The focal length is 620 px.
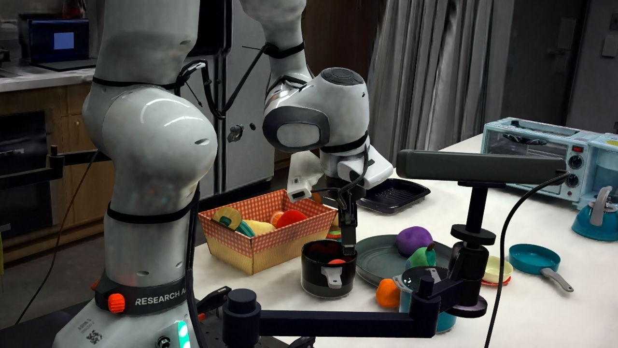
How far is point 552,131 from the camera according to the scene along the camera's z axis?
1.940m

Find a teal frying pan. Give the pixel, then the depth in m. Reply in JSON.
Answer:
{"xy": [543, 266], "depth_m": 1.359}

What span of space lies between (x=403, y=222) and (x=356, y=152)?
2.135 ft

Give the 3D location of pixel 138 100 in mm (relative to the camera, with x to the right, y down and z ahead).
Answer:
(-199, -85, 720)

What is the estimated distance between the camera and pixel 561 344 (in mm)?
1106

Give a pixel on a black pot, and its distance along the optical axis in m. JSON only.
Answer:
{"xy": [316, 276], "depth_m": 1.199}

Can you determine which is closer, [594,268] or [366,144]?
[366,144]

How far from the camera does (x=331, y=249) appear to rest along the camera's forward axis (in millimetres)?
1295

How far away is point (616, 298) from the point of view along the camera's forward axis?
4.221ft

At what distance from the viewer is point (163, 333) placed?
806 millimetres

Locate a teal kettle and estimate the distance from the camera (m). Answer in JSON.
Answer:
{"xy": [592, 225], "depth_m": 1.586}

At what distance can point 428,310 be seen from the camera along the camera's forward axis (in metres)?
0.604

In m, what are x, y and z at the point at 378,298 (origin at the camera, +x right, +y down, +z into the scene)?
(0.135, 0.242, 1.199)

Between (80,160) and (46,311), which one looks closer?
(80,160)

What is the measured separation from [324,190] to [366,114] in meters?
0.144

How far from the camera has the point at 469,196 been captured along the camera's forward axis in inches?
73.36

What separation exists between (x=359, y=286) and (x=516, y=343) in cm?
32.4

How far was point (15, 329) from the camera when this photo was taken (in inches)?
40.58

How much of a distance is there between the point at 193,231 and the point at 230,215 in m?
0.477

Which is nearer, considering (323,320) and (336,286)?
(323,320)
